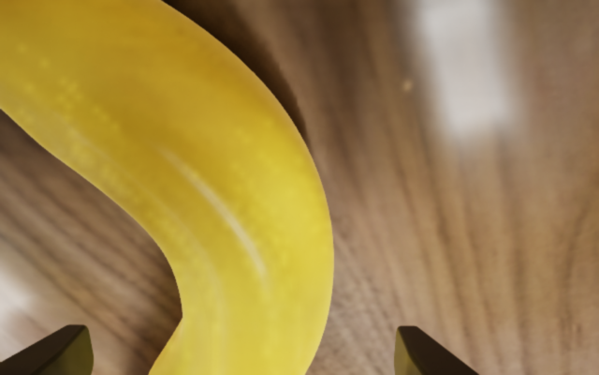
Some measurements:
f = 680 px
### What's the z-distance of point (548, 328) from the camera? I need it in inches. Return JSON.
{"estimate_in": 7.9}

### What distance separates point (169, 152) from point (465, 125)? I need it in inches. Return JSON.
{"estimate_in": 2.7}

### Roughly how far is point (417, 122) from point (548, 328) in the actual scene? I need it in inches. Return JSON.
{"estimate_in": 3.6}

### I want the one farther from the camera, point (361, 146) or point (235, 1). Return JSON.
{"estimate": "point (361, 146)"}

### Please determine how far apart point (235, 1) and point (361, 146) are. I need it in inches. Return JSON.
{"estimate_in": 1.7}

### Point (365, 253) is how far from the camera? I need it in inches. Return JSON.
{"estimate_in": 6.9}

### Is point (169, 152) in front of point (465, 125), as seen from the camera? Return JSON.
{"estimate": true}

